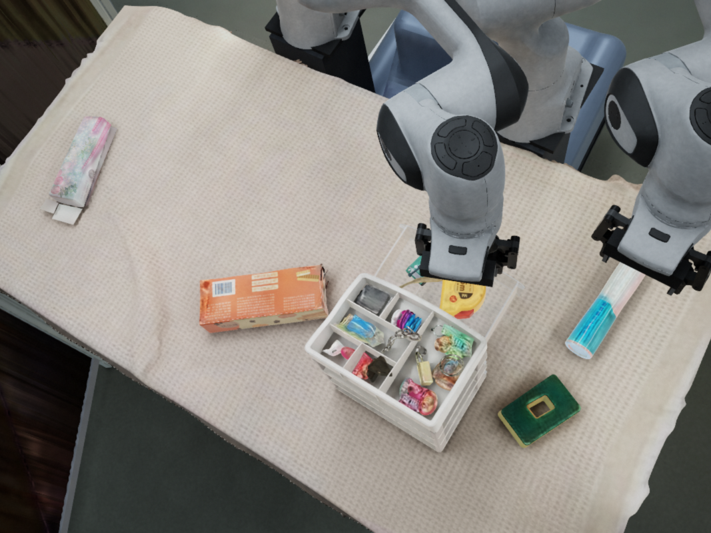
Taking depth into account, what's the distance between the orange box at column 290, row 291 and the long cylinder at column 593, row 318? Around 1.7 ft.
Find how much deeper the point at column 66, row 329 is than the point at column 626, row 504 in this image. My estimate is 0.8 ft.
Which is at a greater distance from the camera, the point at column 554, row 55 or the point at column 128, row 227? Looks like the point at column 128, row 227.
Tell me the distance from the viewpoint to the orange box at column 290, row 291. About 4.2 ft.
The long cylinder at column 593, row 318 — depth? Roughly 3.9 ft.
please estimate depth for the point at column 13, row 236 Roughly 4.8 ft.
